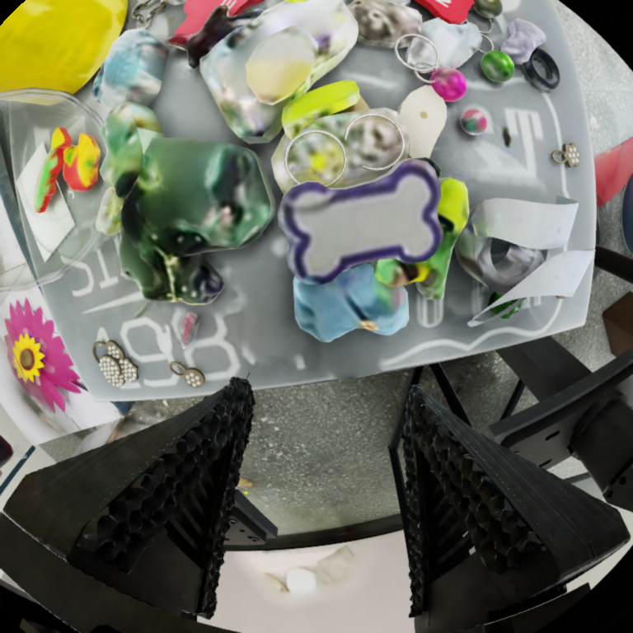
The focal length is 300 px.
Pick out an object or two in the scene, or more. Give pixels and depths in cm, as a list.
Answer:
- white curled strip (507, 217): 8.1 cm
- purple edged bone tag (312, 215): 9.1 cm

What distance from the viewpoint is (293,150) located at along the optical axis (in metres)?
0.09

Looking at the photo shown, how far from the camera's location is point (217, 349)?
14.8cm

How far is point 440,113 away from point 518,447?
8.47 inches

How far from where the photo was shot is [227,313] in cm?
14.0

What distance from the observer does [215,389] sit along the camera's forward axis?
0.522ft

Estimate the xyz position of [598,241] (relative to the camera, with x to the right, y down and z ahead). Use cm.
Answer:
(66.4, -17.5, 45.5)

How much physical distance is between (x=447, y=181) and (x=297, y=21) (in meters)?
0.09

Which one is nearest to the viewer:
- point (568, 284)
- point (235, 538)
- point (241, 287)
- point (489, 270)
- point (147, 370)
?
point (568, 284)

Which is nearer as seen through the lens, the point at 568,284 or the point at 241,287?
the point at 568,284

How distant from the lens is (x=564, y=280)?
7.5cm

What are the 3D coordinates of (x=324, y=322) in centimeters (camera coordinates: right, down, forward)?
(0.3, 0.2, 11.6)

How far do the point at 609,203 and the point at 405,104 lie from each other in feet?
2.52

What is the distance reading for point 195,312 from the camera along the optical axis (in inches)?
5.51

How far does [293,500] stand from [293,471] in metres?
0.17

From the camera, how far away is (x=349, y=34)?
7.6cm

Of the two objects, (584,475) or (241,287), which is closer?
(241,287)

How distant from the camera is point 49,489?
2.7 cm
